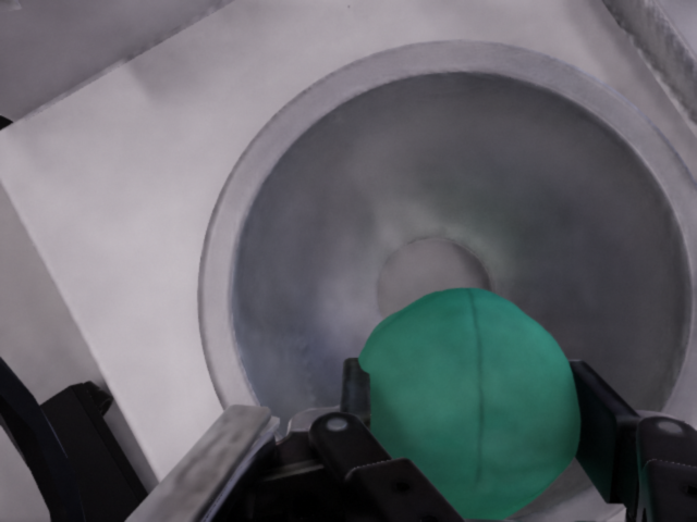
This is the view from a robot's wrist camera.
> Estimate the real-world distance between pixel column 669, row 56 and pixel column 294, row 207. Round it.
13 cm
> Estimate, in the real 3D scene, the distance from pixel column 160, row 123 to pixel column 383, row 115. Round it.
8 cm
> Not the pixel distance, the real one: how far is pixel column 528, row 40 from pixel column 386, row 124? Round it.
6 cm
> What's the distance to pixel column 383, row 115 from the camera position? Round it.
20 cm
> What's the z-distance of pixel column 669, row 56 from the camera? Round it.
17 cm
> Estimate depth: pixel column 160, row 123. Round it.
19 cm
